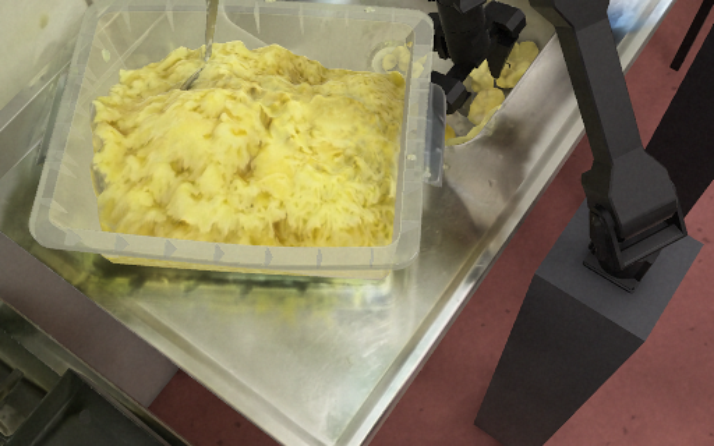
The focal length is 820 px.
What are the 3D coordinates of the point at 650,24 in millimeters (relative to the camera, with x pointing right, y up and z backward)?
(381, 258, -1060)

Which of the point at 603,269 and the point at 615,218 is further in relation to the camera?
the point at 603,269

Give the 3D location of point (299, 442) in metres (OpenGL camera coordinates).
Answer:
(-0.062, -0.234, -0.871)

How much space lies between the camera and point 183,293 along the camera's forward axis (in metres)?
0.95

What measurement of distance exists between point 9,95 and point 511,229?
0.63 meters

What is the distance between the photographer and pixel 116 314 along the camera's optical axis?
37.05 inches

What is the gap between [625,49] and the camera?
3.438 feet

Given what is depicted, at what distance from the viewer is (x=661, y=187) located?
81.9cm

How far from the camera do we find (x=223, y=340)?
0.93m

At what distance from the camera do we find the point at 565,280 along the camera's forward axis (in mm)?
929

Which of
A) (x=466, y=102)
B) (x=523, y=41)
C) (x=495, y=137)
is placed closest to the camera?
(x=495, y=137)

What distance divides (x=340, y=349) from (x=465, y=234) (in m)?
0.20

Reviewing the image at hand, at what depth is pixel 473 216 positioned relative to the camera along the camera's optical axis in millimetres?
976

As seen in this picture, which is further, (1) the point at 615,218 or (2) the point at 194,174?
(2) the point at 194,174

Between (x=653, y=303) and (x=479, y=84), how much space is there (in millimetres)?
449

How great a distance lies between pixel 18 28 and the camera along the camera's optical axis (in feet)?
3.13

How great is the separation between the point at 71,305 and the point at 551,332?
2.645 feet
